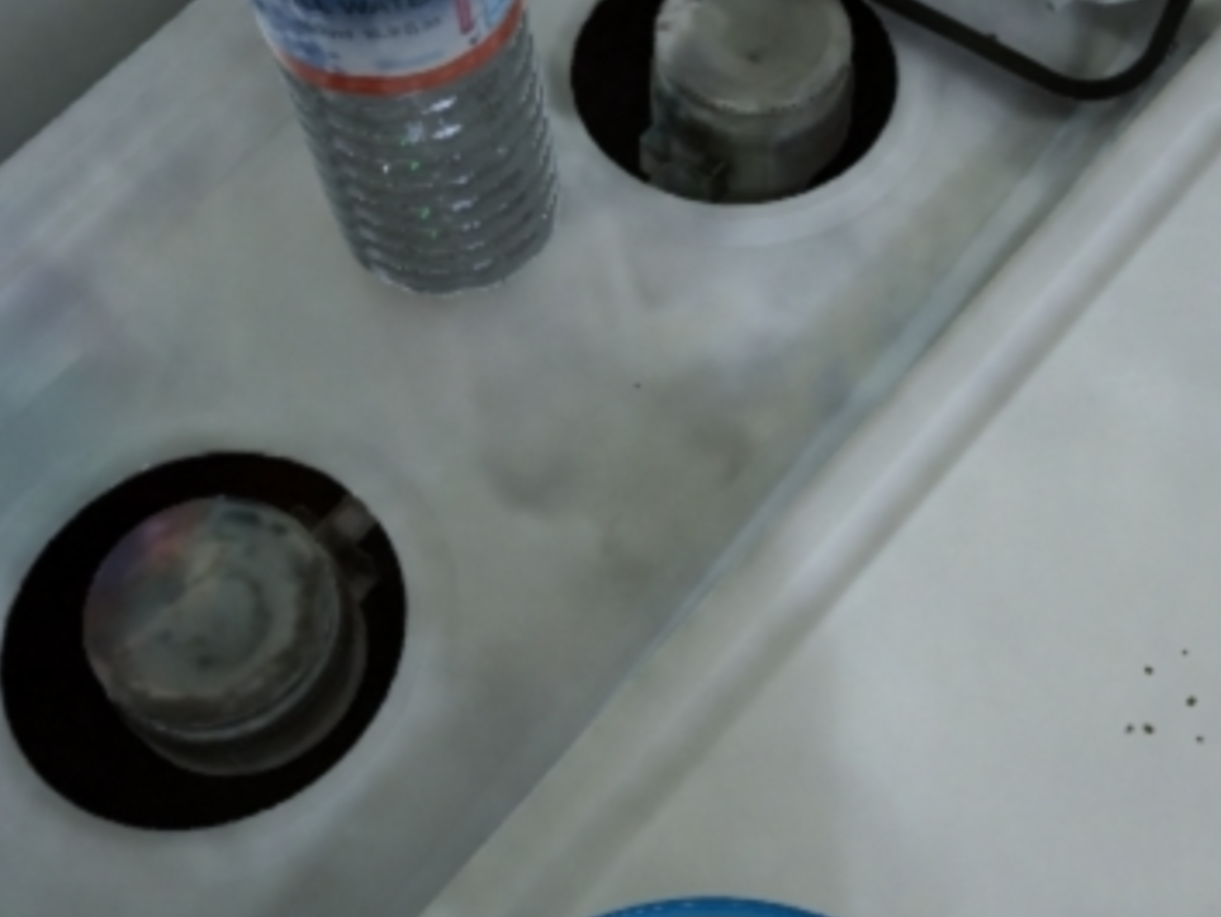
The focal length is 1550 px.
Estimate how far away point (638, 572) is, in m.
0.413
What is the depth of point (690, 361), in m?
0.442
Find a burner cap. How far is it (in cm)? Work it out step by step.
Location: (216, 572)
Endpoints: (121, 708), (303, 526)
Size in the image = sqrt((303 - 121)**2 + (708 - 526)**2) = 257 px
Actual size ~ 6.1 cm
Distance from the camera = focal length * actual size / size in the image = 1550 * 6.1 / 257 = 36.8 cm
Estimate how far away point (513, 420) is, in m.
0.432
